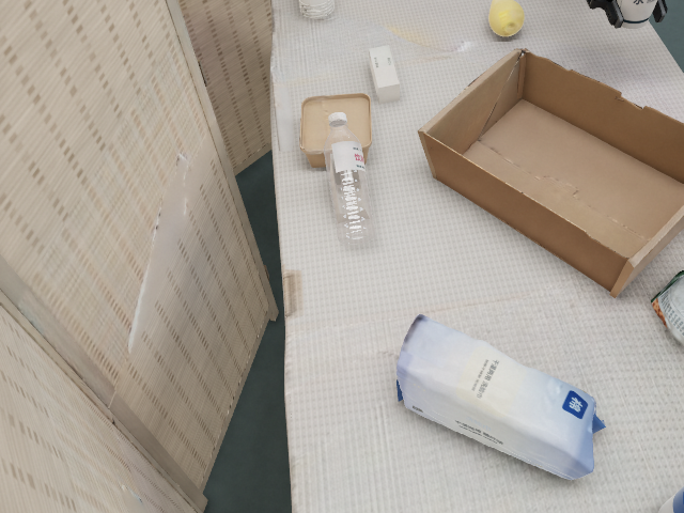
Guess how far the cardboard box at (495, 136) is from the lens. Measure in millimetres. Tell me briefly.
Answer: Roughly 1122 mm from the viewpoint.
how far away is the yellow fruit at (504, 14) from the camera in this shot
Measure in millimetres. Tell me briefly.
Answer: Somewhere near 1224 mm.
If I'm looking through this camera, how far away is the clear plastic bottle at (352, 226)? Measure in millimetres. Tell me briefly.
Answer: It's about 971 mm away.
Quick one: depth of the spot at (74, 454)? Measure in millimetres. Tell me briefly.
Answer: It's 716 mm away.
